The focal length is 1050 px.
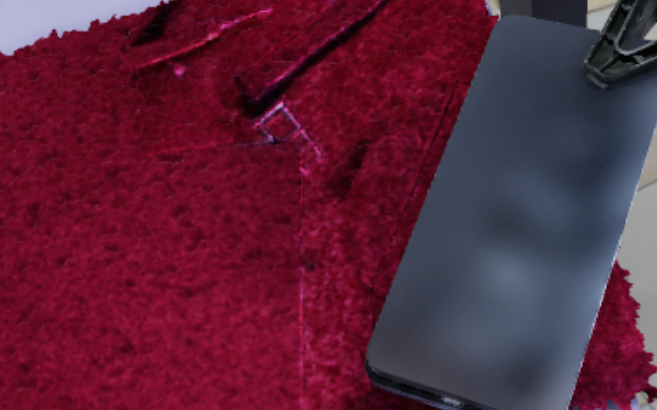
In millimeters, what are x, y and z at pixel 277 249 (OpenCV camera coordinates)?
(-21, 19, 437)

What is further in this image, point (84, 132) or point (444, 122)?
point (84, 132)

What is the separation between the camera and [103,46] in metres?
0.513

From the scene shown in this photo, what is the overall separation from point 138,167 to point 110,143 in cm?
2.1

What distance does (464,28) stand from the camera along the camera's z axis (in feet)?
1.554

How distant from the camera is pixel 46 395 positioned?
1.397 ft

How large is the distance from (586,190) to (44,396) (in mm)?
230

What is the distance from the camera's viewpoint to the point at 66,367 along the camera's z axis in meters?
0.431

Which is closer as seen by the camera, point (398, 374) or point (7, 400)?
point (398, 374)

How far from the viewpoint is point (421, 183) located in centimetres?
44.0

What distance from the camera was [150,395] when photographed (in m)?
0.416

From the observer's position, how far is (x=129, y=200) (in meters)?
0.466

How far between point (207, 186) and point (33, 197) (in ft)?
0.269

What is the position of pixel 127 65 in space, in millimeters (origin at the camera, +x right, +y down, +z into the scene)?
(-96, -67, 505)

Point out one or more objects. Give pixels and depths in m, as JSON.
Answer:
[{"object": "dark grey rounded slab", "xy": [560, 191], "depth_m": 0.382}, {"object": "red shag mat", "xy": [164, 278], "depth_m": 0.442}]

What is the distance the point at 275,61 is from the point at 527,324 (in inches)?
7.53

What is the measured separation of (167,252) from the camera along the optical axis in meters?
0.449
